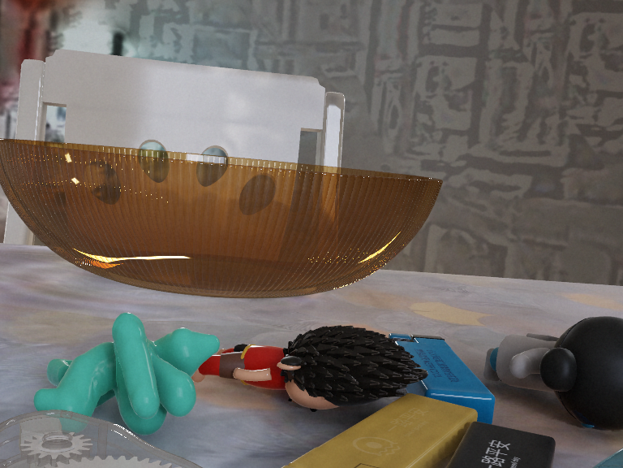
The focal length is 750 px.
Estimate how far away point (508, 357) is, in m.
0.282
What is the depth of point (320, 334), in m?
0.244
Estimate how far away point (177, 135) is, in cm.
86.9
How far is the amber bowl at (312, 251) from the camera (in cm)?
39.6
